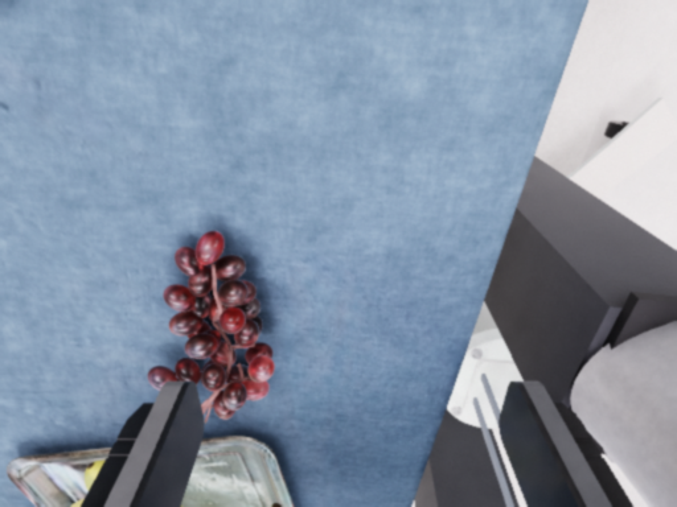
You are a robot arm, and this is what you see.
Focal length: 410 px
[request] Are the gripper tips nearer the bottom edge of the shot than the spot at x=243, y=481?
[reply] No.
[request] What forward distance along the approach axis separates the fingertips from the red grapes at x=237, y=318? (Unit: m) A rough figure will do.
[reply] The red grapes at x=237, y=318: 0.13 m.
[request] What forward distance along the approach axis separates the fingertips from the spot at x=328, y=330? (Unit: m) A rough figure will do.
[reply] The spot at x=328, y=330: 0.17 m.
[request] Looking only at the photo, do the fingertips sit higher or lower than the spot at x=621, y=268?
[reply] In the photo, the fingertips appear lower than the spot at x=621, y=268.
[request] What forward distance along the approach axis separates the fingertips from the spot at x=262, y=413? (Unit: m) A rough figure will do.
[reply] The spot at x=262, y=413: 0.17 m.
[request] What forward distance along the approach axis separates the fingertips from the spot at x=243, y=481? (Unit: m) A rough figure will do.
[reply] The spot at x=243, y=481: 0.17 m.
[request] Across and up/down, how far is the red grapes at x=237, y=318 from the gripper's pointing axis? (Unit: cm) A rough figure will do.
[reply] Move 7 cm to the left and 8 cm down.
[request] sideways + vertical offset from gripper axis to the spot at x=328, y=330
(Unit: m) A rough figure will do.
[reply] To line the gripper up with the spot at x=328, y=330 in its own frame, it should move 0.01 m to the left and 0.12 m down.
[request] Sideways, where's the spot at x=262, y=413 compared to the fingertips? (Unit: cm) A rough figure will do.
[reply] Just about 7 cm to the left.
